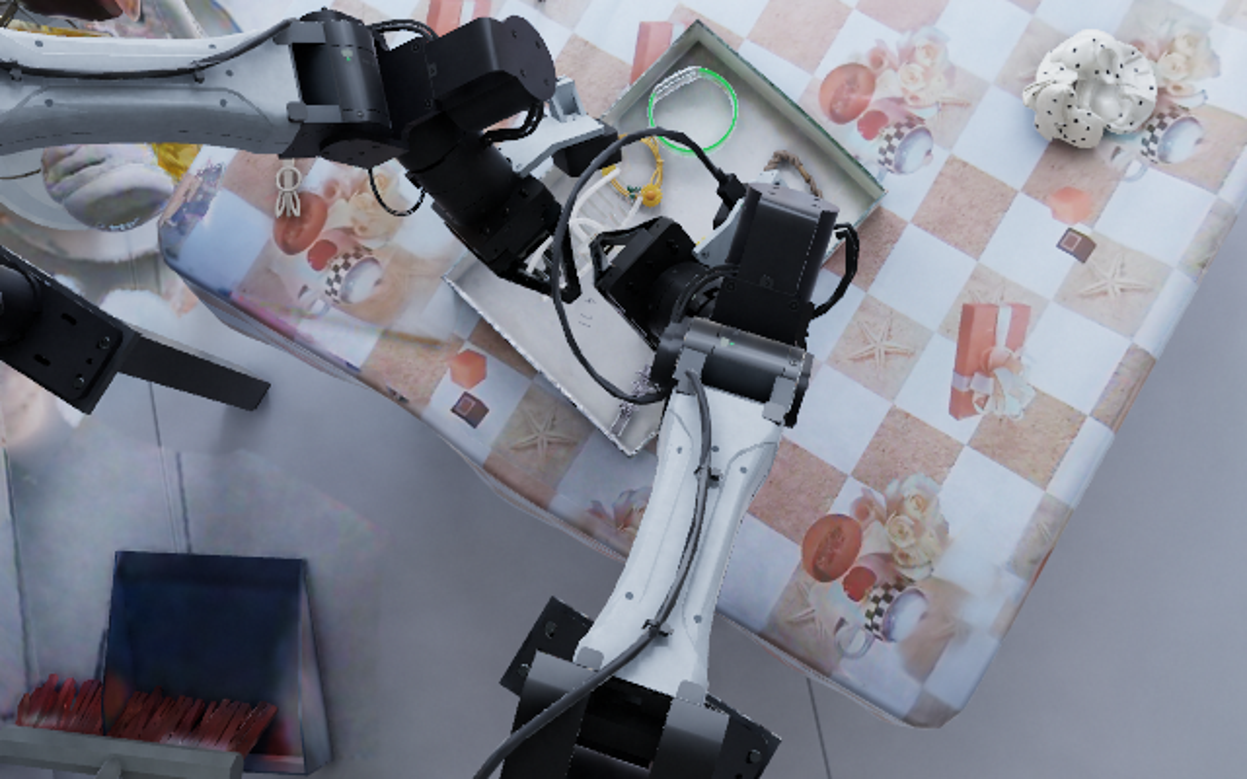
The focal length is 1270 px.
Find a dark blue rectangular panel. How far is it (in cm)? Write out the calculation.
Location: (265, 606)
Opposite edges: (105, 658), (319, 668)
Apparent size = √((319 − 105)² + (668 − 658)²) = 214 px
Physical size ≈ 25.6 cm
Distance = focal length × physical size / apparent size = 1270 × 25.6 / 214 = 151.9 cm
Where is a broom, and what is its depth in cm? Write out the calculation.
Location: (47, 735)
Opposite edges: (17, 720), (253, 746)
Apparent size = √((253 − 17)² + (746 − 720)²) = 237 px
Physical size ≈ 28.5 cm
Distance = focal length × physical size / apparent size = 1270 × 28.5 / 237 = 152.7 cm
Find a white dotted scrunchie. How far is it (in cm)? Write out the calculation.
Location: (1105, 94)
Opposite edges: (1065, 41), (1111, 132)
Apparent size = √((1111 − 1065)² + (132 − 41)²) = 102 px
Physical size ≈ 8.2 cm
Distance = focal length × physical size / apparent size = 1270 × 8.2 / 102 = 102.1 cm
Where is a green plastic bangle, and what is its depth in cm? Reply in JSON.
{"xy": [692, 74], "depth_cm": 103.3}
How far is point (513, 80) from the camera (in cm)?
78.4
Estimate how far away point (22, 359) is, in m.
1.046
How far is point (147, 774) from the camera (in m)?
1.430
